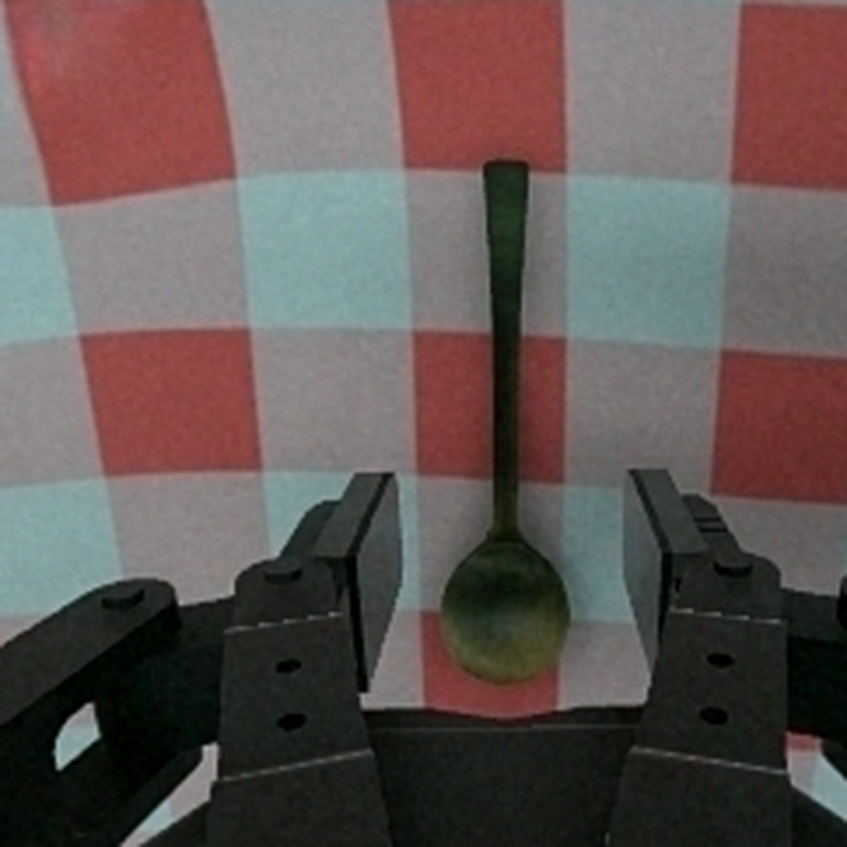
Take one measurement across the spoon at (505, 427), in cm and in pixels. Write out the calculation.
Real span ≈ 13.8 cm
Edges: (505, 157), (505, 686)
Span in pixels = 686 − 157 = 529 px
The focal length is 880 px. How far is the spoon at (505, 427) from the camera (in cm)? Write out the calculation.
Distance from the camera = focal length × real span / span in pixels = 880 × 13.8 / 529 = 23.0 cm
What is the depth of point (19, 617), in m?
0.251
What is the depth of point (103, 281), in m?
0.216
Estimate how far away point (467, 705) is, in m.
0.262
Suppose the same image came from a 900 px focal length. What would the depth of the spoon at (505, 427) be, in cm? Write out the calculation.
Distance from the camera = focal length × real span / span in pixels = 900 × 13.8 / 529 = 23.5 cm
